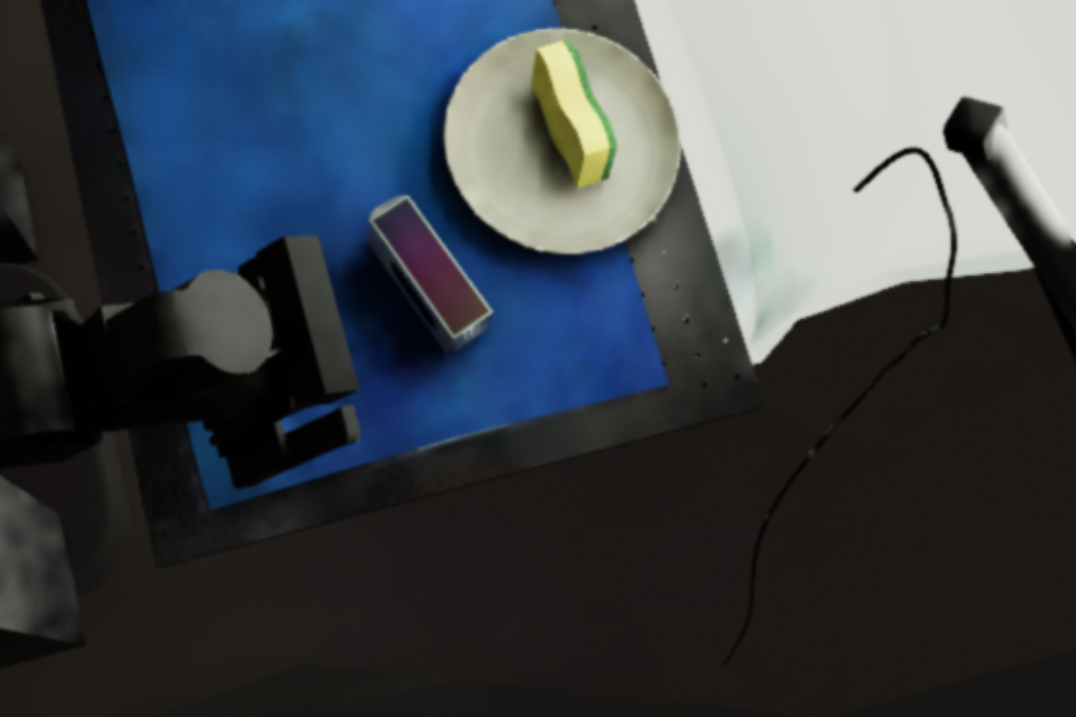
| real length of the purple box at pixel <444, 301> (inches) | 5 |
